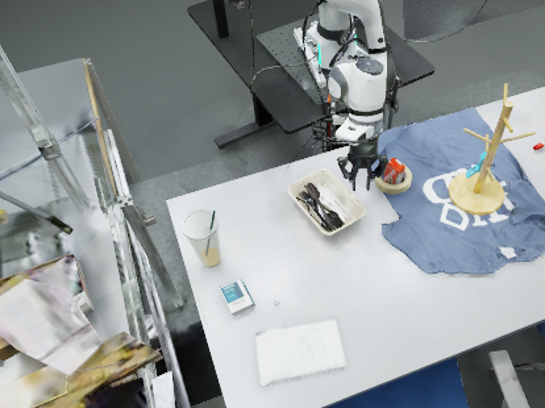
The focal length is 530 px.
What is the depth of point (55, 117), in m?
1.878
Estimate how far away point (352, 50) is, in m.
1.794
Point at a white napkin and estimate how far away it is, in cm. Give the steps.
Location: (323, 346)
Opposite edges: (256, 360), (342, 341)
Span in pixels = √((342 - 256)² + (360 - 341)²) = 88 px
True span ≈ 21.8 cm
Distance = focal length · true span / span in pixels = 530 · 21.8 / 88 = 131.3 cm
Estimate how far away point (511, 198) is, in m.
1.558
